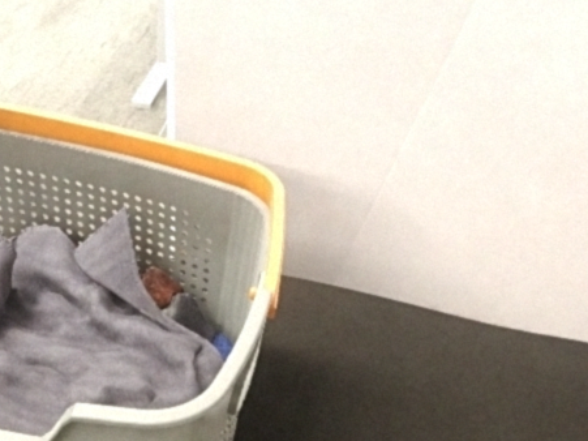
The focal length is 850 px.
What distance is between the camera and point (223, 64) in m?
0.71

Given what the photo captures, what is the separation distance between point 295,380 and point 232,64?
0.27 m

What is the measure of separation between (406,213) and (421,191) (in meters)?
0.03

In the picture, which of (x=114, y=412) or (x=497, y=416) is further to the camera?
(x=497, y=416)

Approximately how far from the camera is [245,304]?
66.6 cm

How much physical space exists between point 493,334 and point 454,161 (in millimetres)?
169

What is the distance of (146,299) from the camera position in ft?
2.11

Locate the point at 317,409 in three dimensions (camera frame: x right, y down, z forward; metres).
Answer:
(0.019, 0.154, 0.691)

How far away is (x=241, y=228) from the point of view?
2.102ft

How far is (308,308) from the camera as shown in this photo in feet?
2.58

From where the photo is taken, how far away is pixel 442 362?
751 millimetres

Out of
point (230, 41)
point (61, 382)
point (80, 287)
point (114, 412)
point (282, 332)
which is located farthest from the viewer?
point (282, 332)

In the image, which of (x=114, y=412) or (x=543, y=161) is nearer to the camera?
(x=114, y=412)

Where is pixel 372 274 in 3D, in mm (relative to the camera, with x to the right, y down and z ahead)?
(75, 53, 827)

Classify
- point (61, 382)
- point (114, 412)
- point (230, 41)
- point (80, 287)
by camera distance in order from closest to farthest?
1. point (114, 412)
2. point (61, 382)
3. point (80, 287)
4. point (230, 41)

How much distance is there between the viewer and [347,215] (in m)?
0.79

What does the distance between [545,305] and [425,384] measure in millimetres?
150

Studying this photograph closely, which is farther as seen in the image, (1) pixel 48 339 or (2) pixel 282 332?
(2) pixel 282 332

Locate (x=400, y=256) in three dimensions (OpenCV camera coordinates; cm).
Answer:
(10.0, 3.4, 80.6)

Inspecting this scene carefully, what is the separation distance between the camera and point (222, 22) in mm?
689

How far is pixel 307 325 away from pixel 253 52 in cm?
24.6

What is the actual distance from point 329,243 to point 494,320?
0.17 meters

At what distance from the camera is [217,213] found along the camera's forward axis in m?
0.64
